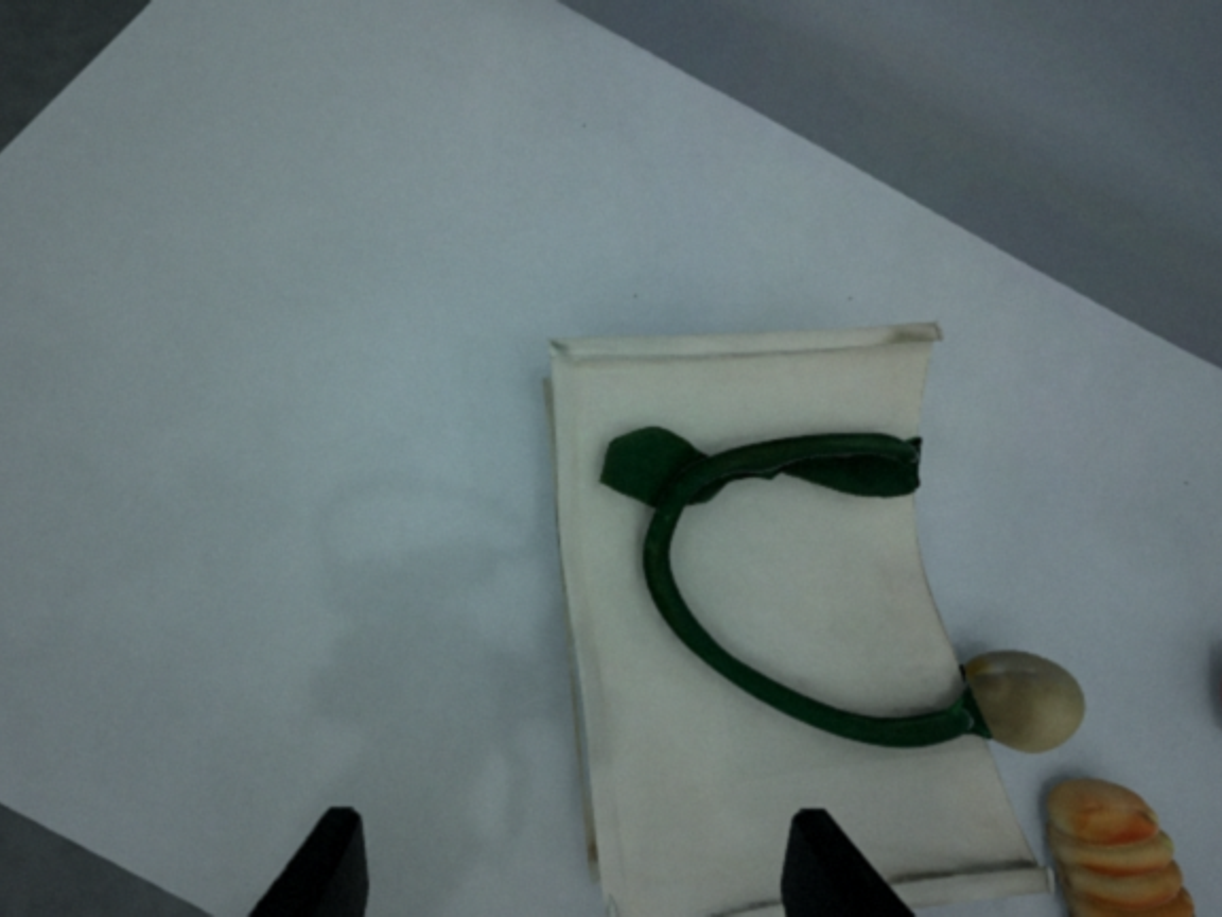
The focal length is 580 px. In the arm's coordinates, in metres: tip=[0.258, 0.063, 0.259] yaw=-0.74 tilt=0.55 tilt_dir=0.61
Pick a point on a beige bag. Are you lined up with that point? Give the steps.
Beige bag: pixel (737, 480)
Spot straight below the gripper: (508, 670)
Error right in the image ≈ 0.128 m
Error up in the image ≈ 0.110 m
Image right, in the arm's axes = (cos(yaw), sin(yaw)) = (cos(-0.74), sin(-0.74)) = (0.738, -0.674)
Image up, in the arm's axes = (-sin(yaw), cos(yaw)) = (0.674, 0.738)
Move = error right * image right + error up * image up = 0.128 * (0.738, -0.674) + 0.110 * (0.674, 0.738) = (0.169, -0.005) m
Target = tip + move = (0.258, 0.063) + (0.169, -0.005) = (0.427, 0.058) m
Distance to move = sqrt(0.169^2 + (-0.005)^2) = 0.169 m
Lined up (within 0.02 m)? 0.169 >= 0.02, so no
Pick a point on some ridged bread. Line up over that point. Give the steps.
Ridged bread: pixel (1091, 845)
Spot straight below the gripper: (508, 670)
Error right in the image ≈ 0.350 m
Error up in the image ≈ -0.102 m
Image right, in the arm's axes = (cos(yaw), sin(yaw)) = (cos(-0.74), sin(-0.74)) = (0.738, -0.674)
Image up, in the arm's axes = (-sin(yaw), cos(yaw)) = (0.674, 0.738)
Move = error right * image right + error up * image up = 0.350 * (0.738, -0.674) + (-0.102) * (0.674, 0.738) = (0.190, -0.311) m
Target = tip + move = (0.258, 0.063) + (0.190, -0.311) = (0.448, -0.248) m
Distance to move = sqrt(0.190^2 + (-0.311)^2) = 0.364 m
Lined up before the move (within 0.02 m)? 0.364 >= 0.02, so no
